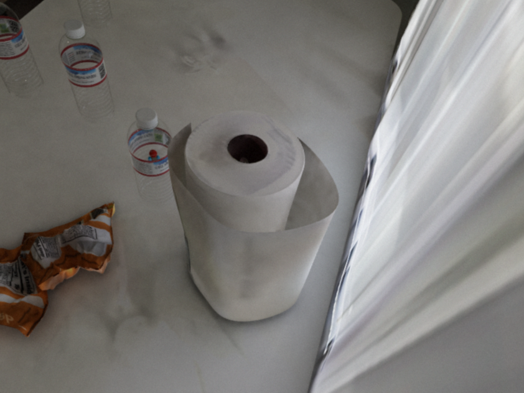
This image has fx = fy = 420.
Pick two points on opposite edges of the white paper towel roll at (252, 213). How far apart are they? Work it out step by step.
Physical span ≈ 18.0 cm
Opposite edges: (183, 227), (338, 197)
Span in the image = √((338 − 183)² + (227 − 197)²) = 158 px
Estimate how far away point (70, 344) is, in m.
0.576
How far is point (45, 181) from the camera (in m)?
0.706
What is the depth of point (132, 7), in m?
0.993
